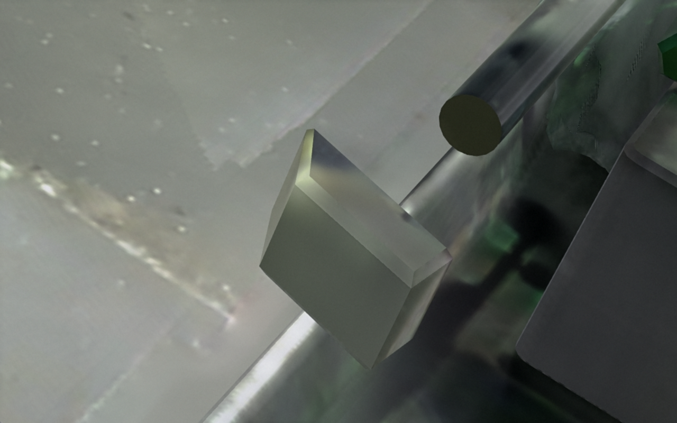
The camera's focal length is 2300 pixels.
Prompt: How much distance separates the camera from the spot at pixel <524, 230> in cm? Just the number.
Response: 103.6

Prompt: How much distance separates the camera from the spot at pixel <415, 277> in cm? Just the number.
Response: 56.6

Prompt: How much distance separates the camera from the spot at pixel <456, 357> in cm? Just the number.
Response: 95.4

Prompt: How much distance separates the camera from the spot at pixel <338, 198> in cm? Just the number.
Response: 57.7

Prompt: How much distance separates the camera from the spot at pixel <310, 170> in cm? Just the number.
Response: 58.2

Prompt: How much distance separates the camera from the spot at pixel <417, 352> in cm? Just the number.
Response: 94.8

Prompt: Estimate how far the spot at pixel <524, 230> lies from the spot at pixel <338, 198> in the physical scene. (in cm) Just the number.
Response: 46.6

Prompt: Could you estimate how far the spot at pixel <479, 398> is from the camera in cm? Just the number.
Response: 94.0

